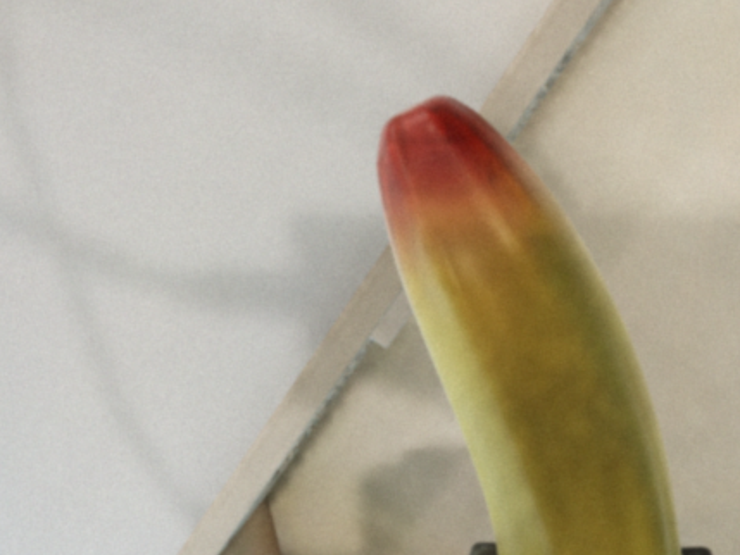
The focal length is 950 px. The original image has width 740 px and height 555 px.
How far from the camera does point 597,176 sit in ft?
0.90

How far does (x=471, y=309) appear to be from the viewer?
14.7cm

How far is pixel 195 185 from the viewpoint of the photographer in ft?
1.01

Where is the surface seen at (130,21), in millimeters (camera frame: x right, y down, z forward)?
(-61, -69, 300)

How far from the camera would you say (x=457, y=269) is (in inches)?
5.78

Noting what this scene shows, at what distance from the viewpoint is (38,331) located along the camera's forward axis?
1.088 ft

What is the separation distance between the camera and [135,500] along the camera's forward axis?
34.0 cm

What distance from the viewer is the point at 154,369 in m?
0.33

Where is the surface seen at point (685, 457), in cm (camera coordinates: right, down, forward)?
(10.1, 5.7, 28.6)

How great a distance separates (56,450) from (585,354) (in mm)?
240

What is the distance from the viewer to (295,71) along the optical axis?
0.29 metres

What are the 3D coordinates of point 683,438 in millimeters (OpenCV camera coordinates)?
(100, 51, 284)

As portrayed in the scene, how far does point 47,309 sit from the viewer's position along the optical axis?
1.079 feet
